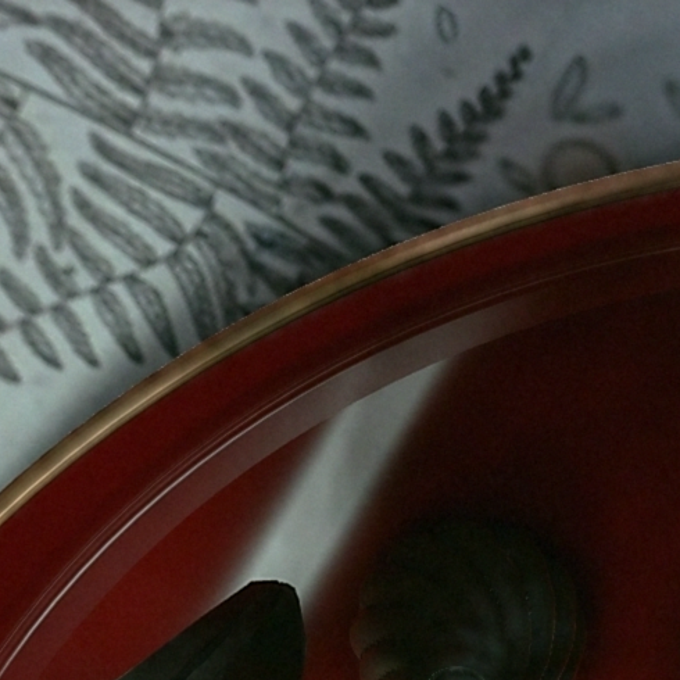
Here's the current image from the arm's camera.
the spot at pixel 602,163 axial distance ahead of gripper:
43 millimetres
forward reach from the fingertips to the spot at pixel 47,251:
37 millimetres
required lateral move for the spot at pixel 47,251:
left
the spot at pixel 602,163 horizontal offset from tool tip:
13 millimetres right
